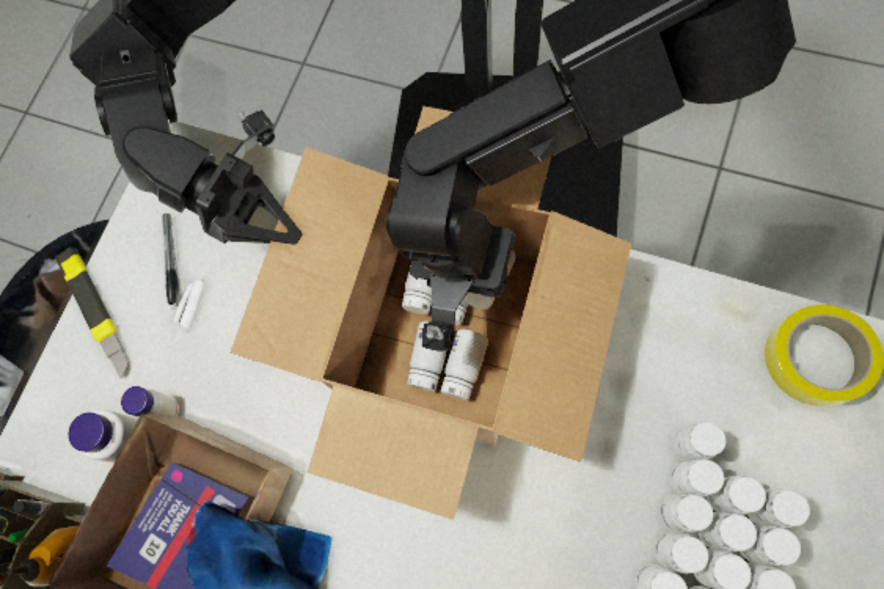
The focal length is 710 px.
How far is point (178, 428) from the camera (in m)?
0.819
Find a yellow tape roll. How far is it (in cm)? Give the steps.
Position in the image: (836, 319)
Endpoints: (807, 306), (839, 403)
Span in the image = √((839 − 807)² + (403 − 306)²) = 102 px
Actual span ≈ 10.9 cm
Distance from the camera = focal length × actual span / span in the image = 710 × 10.9 / 102 = 75.9 cm
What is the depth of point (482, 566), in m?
0.798
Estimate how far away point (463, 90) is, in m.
1.975
